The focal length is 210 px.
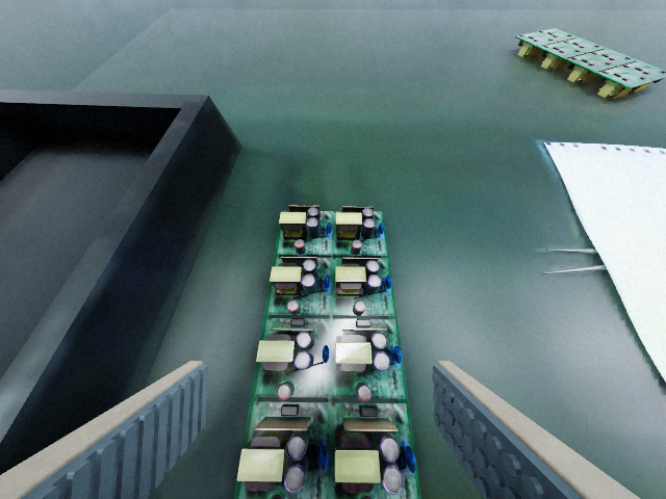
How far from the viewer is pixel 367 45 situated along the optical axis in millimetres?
311

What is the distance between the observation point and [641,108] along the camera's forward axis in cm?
22.8

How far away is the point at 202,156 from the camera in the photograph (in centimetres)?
14.5

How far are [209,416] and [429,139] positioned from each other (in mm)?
262

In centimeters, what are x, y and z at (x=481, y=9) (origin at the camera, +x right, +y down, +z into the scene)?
(27.9, -45.1, 38.9)

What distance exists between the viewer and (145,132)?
17.6 centimetres

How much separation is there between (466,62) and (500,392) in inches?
15.13

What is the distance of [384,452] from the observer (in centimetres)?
8.0

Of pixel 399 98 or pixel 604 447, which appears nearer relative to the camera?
pixel 604 447

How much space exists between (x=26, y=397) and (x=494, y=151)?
0.312 m

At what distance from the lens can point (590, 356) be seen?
0.112 metres

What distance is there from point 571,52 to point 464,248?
342 millimetres

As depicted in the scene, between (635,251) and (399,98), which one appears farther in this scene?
(399,98)

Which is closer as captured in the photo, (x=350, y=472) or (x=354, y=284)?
(x=350, y=472)

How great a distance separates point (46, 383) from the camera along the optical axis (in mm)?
70

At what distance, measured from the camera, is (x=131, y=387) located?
0.099 meters

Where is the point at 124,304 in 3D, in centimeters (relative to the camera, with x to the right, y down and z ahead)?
(-9.6, 2.5, 9.5)
